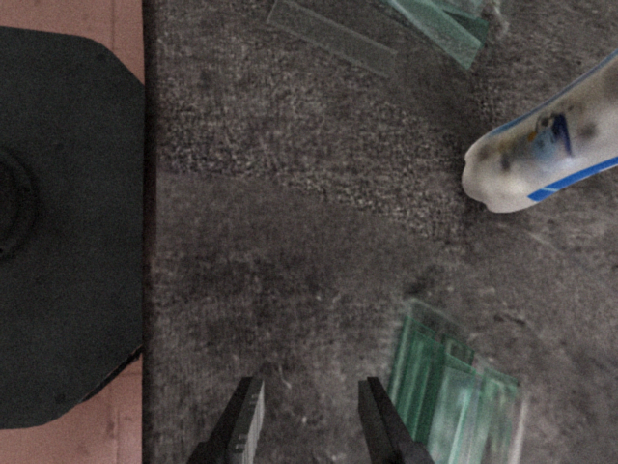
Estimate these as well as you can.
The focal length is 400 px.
the spot at (x=45, y=65) depth - 61 cm
lens-to-clear glass strip seen at (x=337, y=44) distance - 31 cm
measured depth of the white water bottle seen at (x=582, y=151) - 22 cm
the spot at (x=14, y=119) depth - 58 cm
camera-to-spot at (x=56, y=396) distance - 52 cm
depth reading for the spot at (x=123, y=236) - 58 cm
the spot at (x=0, y=345) distance to camera - 52 cm
est. distance the white water bottle seen at (x=582, y=151) to the clear glass strip seen at (x=337, y=44) - 19 cm
